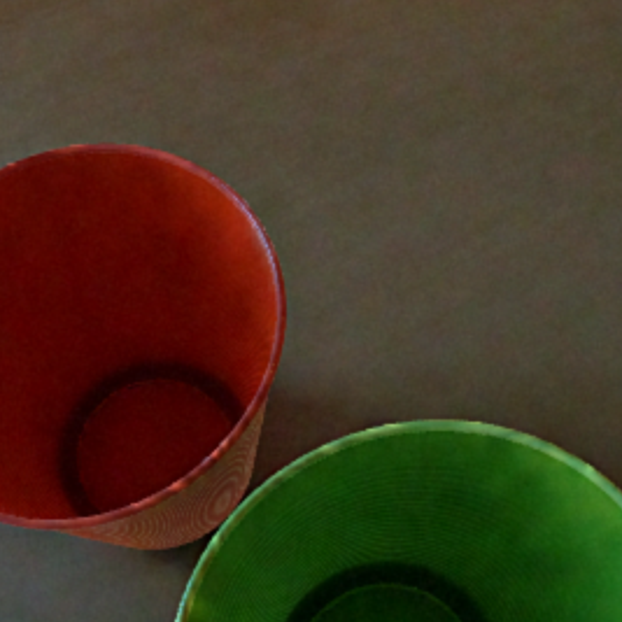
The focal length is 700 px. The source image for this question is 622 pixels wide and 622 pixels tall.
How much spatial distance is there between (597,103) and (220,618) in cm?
23.4

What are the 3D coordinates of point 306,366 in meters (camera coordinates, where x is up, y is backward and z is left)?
(-0.016, -0.200, 0.001)

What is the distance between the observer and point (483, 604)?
16.0 centimetres

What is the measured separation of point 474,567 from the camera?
0.501 feet

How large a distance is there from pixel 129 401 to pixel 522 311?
4.71 inches

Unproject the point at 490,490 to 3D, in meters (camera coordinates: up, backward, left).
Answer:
(-0.033, -0.122, -0.032)

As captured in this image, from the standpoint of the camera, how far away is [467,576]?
0.521 ft

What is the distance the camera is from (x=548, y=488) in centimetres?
11.2

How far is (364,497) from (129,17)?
0.778ft

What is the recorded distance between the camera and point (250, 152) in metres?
0.239

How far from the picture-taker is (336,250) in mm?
219

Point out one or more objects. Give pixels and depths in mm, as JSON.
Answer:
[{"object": "red-orange plastic cup", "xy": [87, 408], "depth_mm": 192}]

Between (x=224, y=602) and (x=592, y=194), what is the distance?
0.615ft

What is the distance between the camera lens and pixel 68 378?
0.601 ft

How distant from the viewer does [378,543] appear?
15.6 cm
